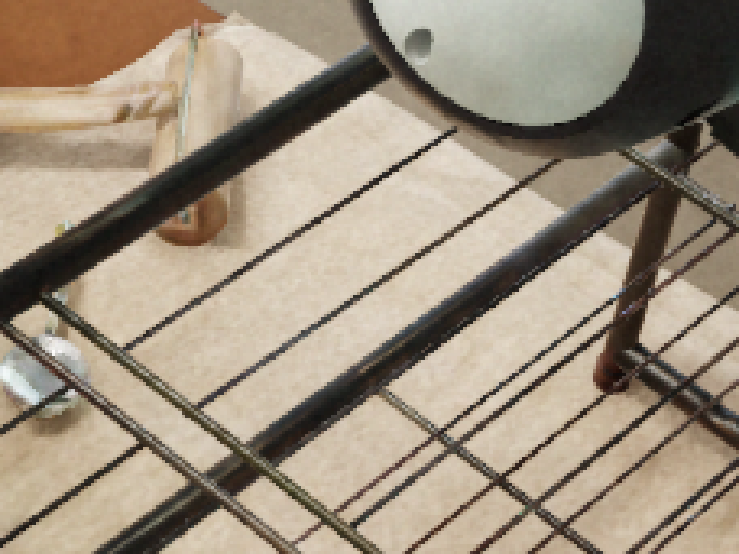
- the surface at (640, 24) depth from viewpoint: 0.6 m
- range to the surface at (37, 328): 1.3 m
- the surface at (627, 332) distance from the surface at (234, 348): 0.2 m
